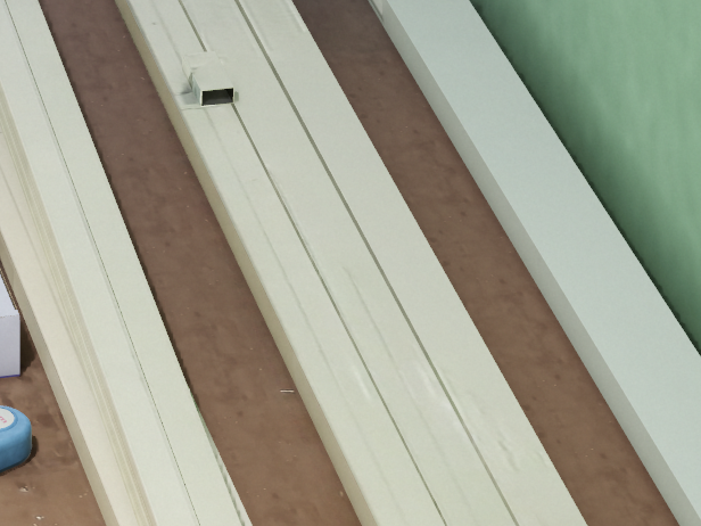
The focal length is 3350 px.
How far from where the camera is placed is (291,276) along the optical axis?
3566 mm

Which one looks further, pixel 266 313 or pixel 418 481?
pixel 266 313

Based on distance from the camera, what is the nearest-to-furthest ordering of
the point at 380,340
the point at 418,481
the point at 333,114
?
the point at 418,481
the point at 380,340
the point at 333,114

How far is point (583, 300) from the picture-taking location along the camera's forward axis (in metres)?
3.541

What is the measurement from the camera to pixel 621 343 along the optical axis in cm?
347.1

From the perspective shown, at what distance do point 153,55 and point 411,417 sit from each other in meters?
0.807

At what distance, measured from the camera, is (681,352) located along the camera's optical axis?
11.355 feet

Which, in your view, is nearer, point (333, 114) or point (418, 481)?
point (418, 481)

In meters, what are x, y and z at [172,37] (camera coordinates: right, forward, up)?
(-0.214, 4.023, 0.271)

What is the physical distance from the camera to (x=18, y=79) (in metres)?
3.784

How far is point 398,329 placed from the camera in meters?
3.484

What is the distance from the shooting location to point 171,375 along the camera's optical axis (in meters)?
3.278

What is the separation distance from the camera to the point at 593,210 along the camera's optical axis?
370.3cm

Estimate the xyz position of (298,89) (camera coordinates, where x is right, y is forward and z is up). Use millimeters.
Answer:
(-61, 3923, 203)

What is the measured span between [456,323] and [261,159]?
398 mm

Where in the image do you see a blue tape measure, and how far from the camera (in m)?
(0, 428), 3.297 m

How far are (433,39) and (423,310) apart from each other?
1.995ft

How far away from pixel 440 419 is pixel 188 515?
0.365m
